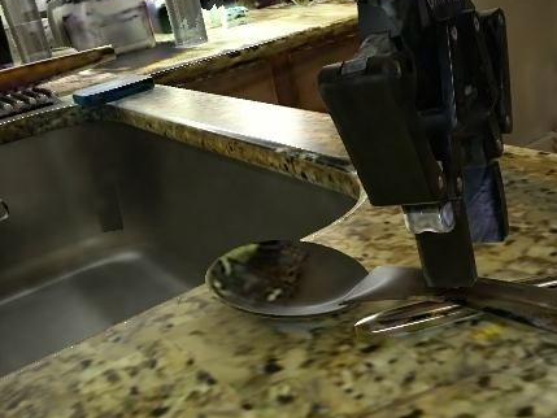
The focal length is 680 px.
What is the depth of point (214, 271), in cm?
36.7
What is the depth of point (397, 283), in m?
0.32
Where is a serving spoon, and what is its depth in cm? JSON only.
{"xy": [312, 274], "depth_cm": 37.3}
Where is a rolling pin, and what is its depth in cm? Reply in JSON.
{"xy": [27, 77], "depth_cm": 110.6}
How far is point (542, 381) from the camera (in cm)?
27.1
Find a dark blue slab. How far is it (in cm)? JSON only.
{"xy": [96, 98], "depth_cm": 99.1}
